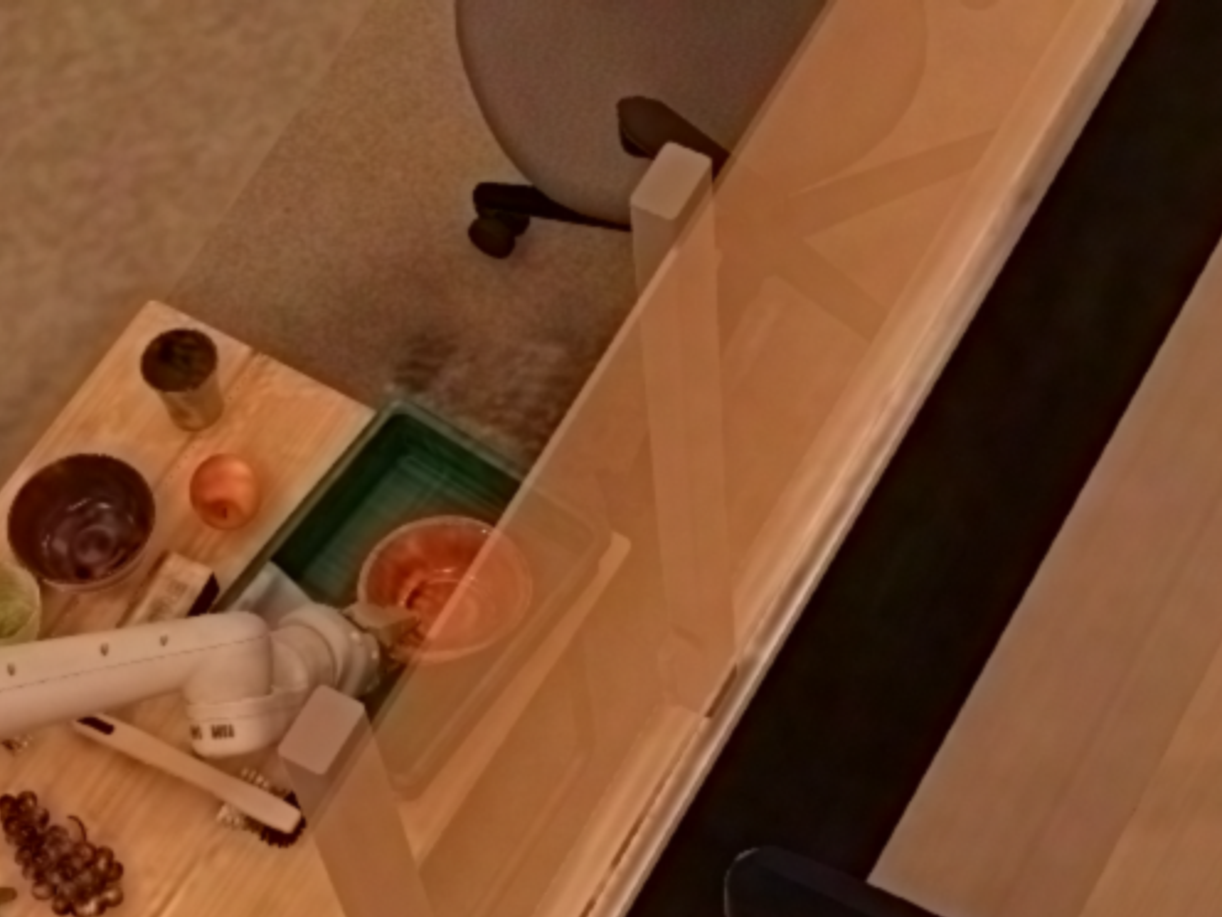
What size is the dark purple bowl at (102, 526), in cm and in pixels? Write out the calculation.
True size ≈ 14.4 cm
Edge pixels: (7, 523), (154, 523)
Size in the image = 154 - 7 = 147 px
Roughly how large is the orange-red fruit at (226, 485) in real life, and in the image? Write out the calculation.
True size ≈ 7.4 cm
Edge pixels: (226, 453), (226, 529)
Size in the image = 529 - 453 = 76 px
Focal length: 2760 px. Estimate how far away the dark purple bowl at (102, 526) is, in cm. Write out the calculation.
Distance from the camera = focal length × true size / size in the image = 2760 × 14.4 / 147 = 270.4 cm
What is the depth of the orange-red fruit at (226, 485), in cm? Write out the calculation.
Distance from the camera = focal length × true size / size in the image = 2760 × 7.4 / 76 = 268.7 cm
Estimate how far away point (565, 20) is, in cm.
283.9
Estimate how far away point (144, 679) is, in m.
2.34
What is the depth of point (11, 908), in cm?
258.1
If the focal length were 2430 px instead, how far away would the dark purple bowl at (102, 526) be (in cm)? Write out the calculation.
Distance from the camera = focal length × true size / size in the image = 2430 × 14.4 / 147 = 238.0 cm
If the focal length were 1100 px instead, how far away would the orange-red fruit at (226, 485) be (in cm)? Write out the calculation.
Distance from the camera = focal length × true size / size in the image = 1100 × 7.4 / 76 = 107.1 cm
